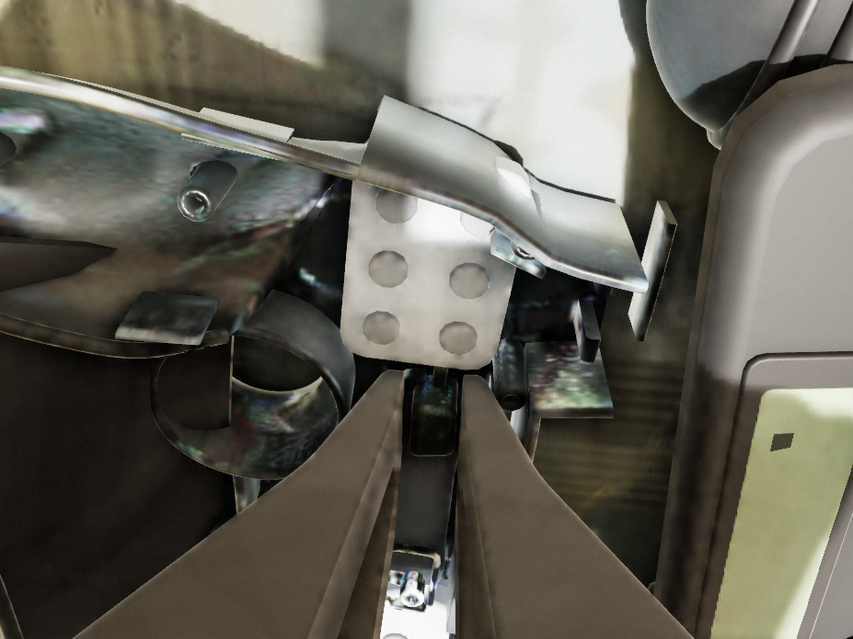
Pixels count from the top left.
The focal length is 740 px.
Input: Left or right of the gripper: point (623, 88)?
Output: right
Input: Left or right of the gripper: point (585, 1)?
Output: right
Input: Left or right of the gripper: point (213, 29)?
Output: left
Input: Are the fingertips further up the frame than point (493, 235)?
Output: no
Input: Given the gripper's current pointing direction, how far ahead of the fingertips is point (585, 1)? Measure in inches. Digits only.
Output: 0.4
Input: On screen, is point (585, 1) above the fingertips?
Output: yes
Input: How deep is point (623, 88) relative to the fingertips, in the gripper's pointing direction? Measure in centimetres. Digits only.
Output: 0.9
